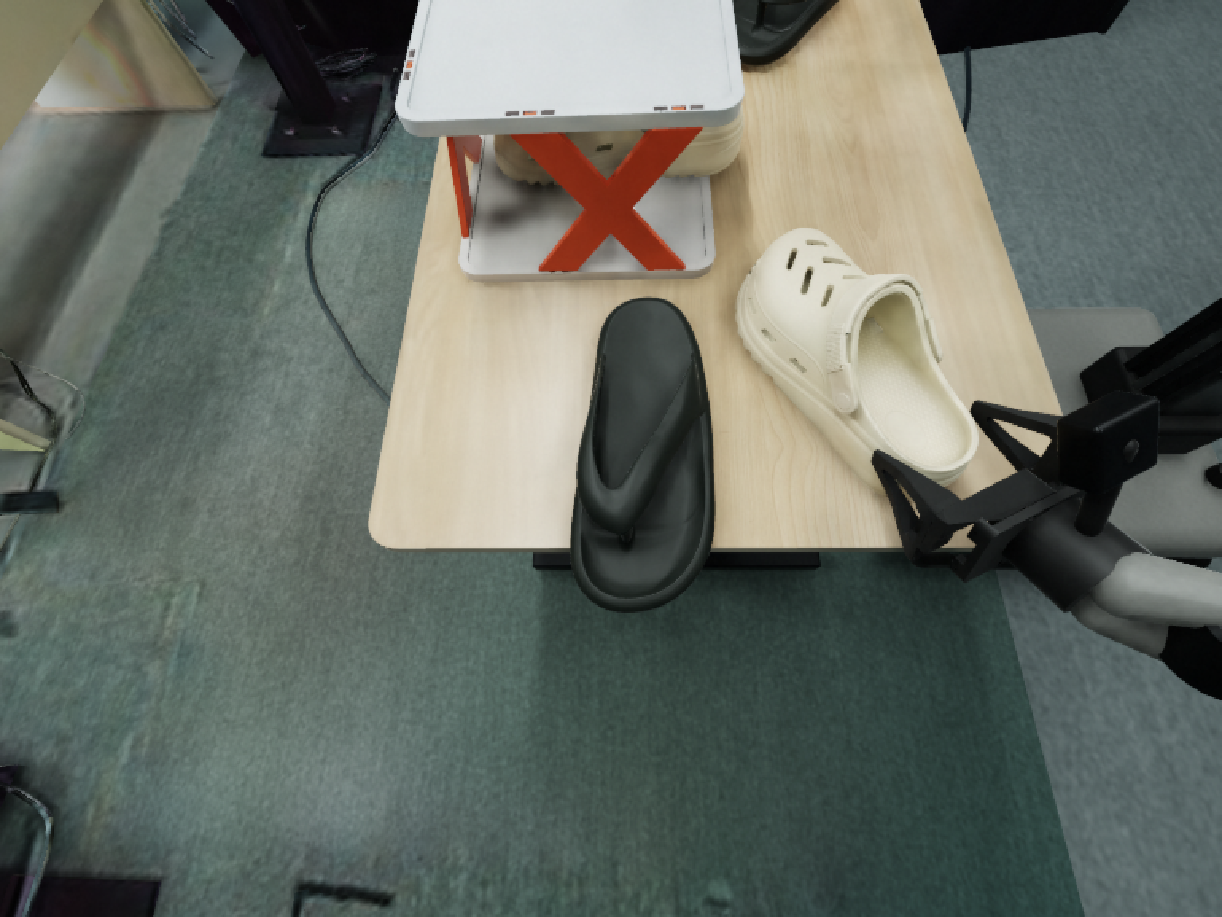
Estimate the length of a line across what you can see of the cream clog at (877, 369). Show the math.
Actual size: about 24.2 cm
Edge pixels: (768, 246), (965, 468)
Apparent size = sqrt((965 - 768)^2 + (468 - 246)^2) = 297 px
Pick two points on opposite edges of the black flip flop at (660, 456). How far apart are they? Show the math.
Actual size: about 11.3 cm
Edge pixels: (579, 449), (714, 461)
Apparent size = sqrt((714 - 579)^2 + (461 - 449)^2) = 136 px
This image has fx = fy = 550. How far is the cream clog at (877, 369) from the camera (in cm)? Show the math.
Depth = focal length * actual size / apparent size = 550 * 24.2 / 297 = 44.8 cm
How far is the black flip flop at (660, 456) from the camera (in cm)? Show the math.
Depth = focal length * actual size / apparent size = 550 * 11.3 / 136 = 45.7 cm
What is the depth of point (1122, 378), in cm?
88.0
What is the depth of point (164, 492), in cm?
117.4
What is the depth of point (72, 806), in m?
0.952
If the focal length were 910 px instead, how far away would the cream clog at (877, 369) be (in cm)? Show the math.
Depth = focal length * actual size / apparent size = 910 * 24.2 / 297 = 74.1 cm
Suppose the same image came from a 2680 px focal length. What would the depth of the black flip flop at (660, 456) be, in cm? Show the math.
Depth = focal length * actual size / apparent size = 2680 * 11.3 / 136 = 222.7 cm
